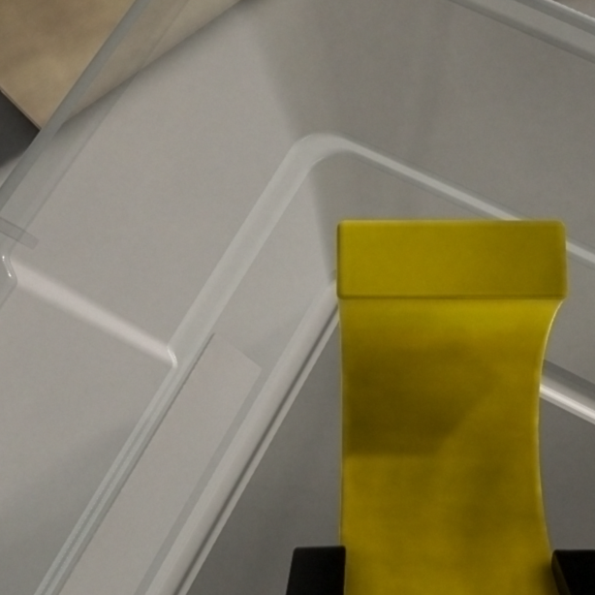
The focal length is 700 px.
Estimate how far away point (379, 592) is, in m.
0.09
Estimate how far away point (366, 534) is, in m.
0.10
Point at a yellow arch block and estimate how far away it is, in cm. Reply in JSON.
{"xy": [448, 400], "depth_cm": 10.4}
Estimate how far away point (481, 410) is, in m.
0.10
